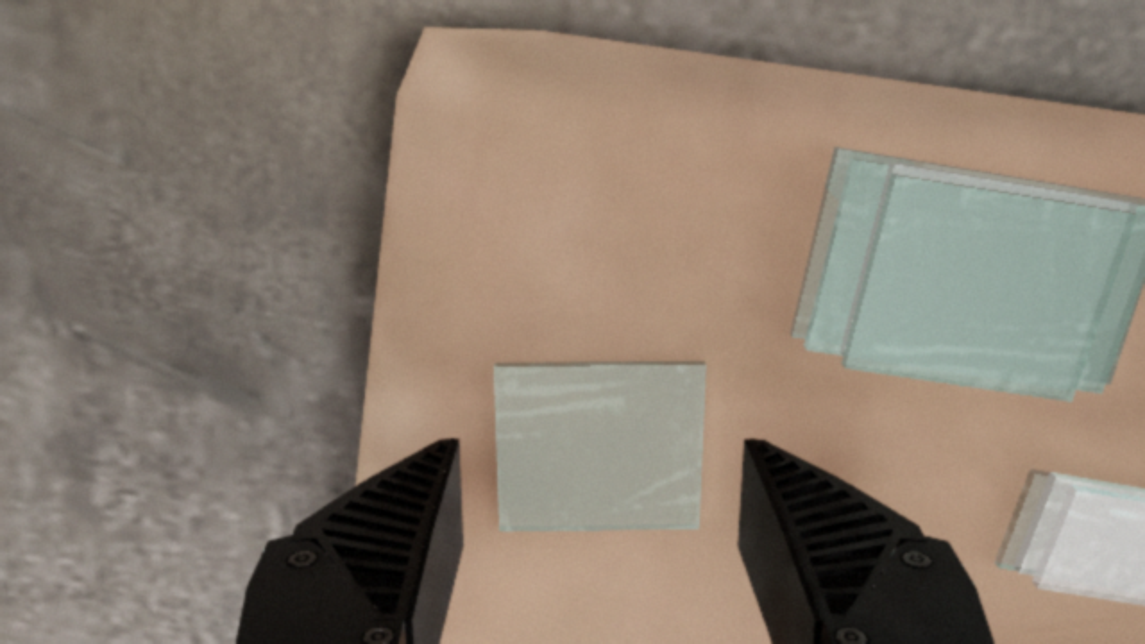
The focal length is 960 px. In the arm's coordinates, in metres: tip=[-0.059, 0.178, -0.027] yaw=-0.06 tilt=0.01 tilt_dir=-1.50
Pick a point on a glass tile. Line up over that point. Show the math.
Glass tile: pixel (566, 480)
Where the gripper would land: (598, 456)
Gap right in the picture ~ -0.008 m
Gap up in the picture ~ -0.006 m
Picture right, in the arm's axes = (cos(yaw), sin(yaw)) = (cos(-0.06), sin(-0.06)) = (0.998, -0.060)
Picture up, in the arm's axes = (-sin(yaw), cos(yaw)) = (0.060, 0.998)
Move = gap right * picture right + gap up * picture up = -0.008 * (0.998, -0.060) + (-0.006) * (0.060, 0.998) = (-0.008, -0.006) m
Target = tip + move = (-0.059, 0.178) + (-0.008, -0.006) = (-0.067, 0.172) m
Distance to move = sqrt((-0.008)**2 + (-0.006)**2) = 0.010 m
Already lined up (within 0.02 m)? 0.010 < 0.02, so yes
